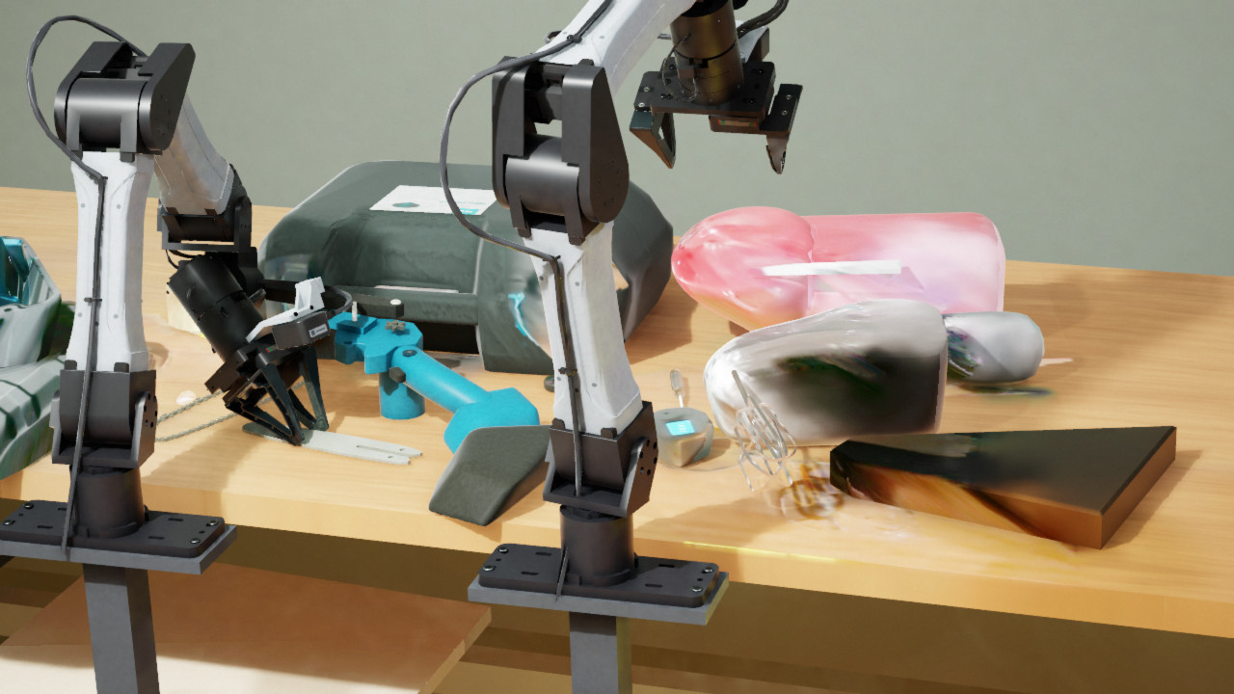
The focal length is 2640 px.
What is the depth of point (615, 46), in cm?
209.9
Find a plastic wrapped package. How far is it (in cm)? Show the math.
Pixel: (791, 371)
Edges: (718, 427), (947, 345)
Size in the image = √((947 − 718)² + (427 − 345)²) = 243 px
Physical size ≈ 22.9 cm
Depth = focal length × physical size / size in the image = 2640 × 22.9 / 243 = 248.8 cm
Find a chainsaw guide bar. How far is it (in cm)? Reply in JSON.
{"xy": [369, 453], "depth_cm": 253.4}
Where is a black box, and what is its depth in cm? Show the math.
Pixel: (1038, 476)
Edges: (852, 497), (1151, 487)
Size in the image = √((1151 − 852)² + (497 − 487)²) = 299 px
Physical size ≈ 26.9 cm
Depth = focal length × physical size / size in the image = 2640 × 26.9 / 299 = 237.5 cm
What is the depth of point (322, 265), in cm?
274.7
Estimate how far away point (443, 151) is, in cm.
205.6
